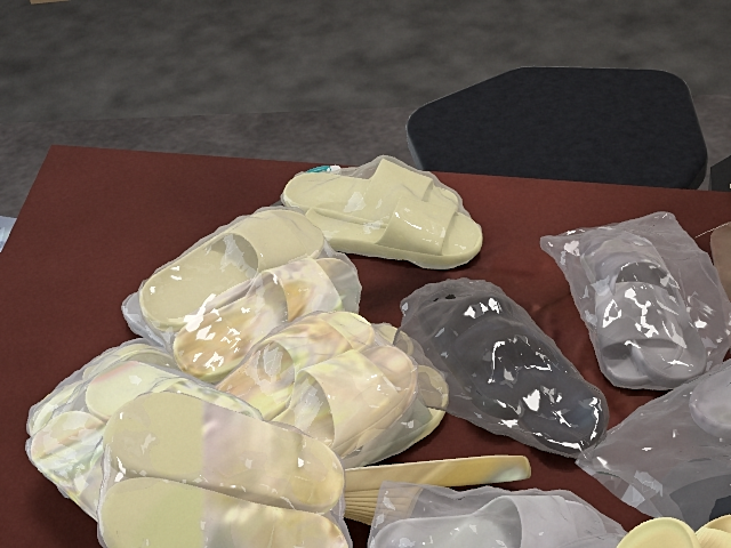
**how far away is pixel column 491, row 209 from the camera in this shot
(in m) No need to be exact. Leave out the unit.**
1.7

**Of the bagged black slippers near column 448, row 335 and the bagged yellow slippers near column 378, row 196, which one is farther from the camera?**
bagged yellow slippers

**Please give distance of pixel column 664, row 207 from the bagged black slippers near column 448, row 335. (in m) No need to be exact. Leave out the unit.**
0.4

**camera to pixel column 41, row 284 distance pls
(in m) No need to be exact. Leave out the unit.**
1.7

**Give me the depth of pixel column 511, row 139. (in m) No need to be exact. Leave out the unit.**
2.0

